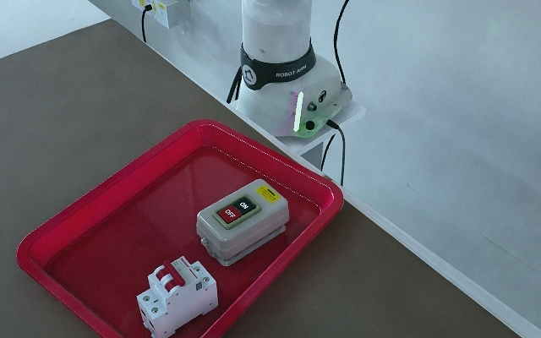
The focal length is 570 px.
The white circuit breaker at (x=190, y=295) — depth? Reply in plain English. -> From where the picture was taken, the white circuit breaker at (x=190, y=295) is about 598 mm away.
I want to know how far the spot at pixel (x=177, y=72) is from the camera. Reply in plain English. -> In camera coordinates, the spot at pixel (x=177, y=72) has a depth of 987 mm.
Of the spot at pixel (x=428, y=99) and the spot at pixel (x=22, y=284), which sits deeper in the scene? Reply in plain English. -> In this photo, of the spot at pixel (x=428, y=99) and the spot at pixel (x=22, y=284), the more distant one is the spot at pixel (x=428, y=99).
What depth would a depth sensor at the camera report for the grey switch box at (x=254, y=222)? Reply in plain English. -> The grey switch box at (x=254, y=222) is at a depth of 669 mm.
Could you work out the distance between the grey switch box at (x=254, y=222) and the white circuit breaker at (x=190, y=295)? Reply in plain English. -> The straight-line distance between the grey switch box at (x=254, y=222) and the white circuit breaker at (x=190, y=295) is 119 mm.
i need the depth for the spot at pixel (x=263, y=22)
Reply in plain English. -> From the lens, the spot at pixel (x=263, y=22) is about 870 mm away.
